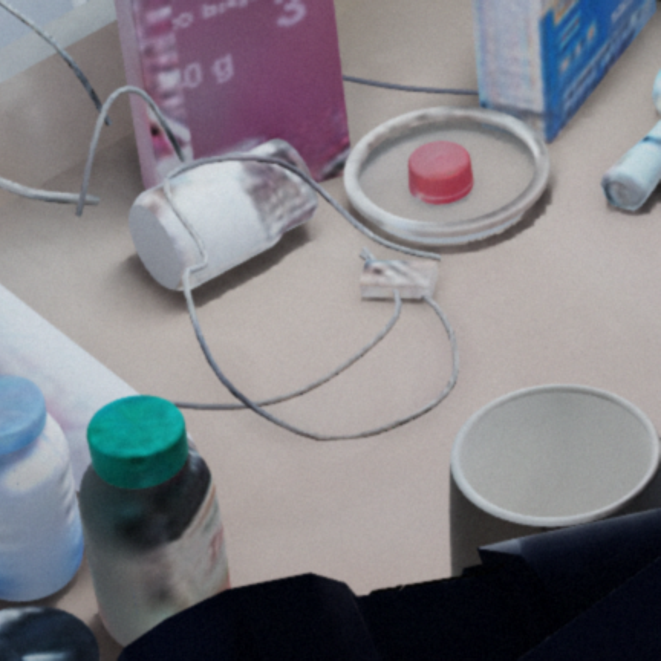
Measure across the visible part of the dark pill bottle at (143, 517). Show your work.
Real span ≈ 5.8 cm
Endpoints: (82, 530), (218, 503)
Span in pixels = √((218 - 82)² + (530 - 503)²) = 139 px
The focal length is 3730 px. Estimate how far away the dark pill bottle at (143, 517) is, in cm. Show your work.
Depth = focal length × real span / span in pixels = 3730 × 5.8 / 139 = 155.6 cm
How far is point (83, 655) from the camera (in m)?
1.554
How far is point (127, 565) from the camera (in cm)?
156.4
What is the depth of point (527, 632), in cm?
103.1
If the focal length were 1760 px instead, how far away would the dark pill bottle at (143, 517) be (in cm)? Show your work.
Depth = focal length × real span / span in pixels = 1760 × 5.8 / 139 = 73.4 cm
